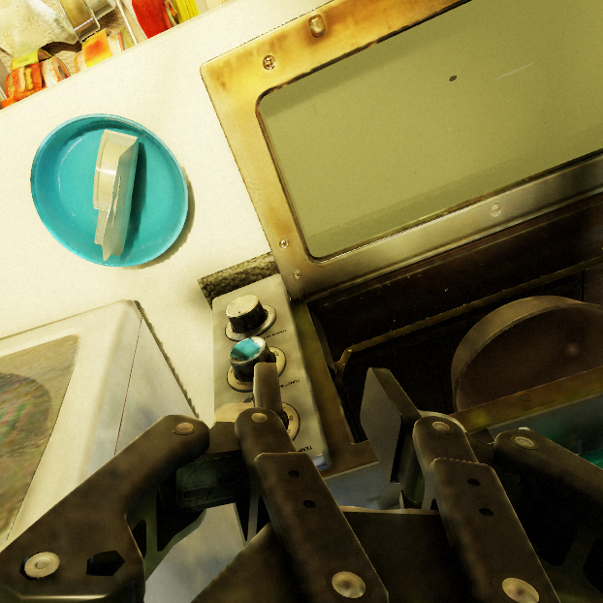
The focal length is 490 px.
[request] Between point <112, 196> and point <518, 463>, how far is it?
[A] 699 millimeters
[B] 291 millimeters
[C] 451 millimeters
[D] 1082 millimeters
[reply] B
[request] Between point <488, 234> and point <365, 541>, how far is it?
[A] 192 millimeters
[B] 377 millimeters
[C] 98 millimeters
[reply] B
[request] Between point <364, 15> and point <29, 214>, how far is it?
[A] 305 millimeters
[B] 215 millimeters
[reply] A
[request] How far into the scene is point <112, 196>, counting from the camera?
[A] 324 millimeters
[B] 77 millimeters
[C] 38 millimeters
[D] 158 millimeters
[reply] A
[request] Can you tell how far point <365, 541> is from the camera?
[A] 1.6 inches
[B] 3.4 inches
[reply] B
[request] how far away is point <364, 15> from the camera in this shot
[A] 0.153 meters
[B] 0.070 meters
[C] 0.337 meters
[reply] C
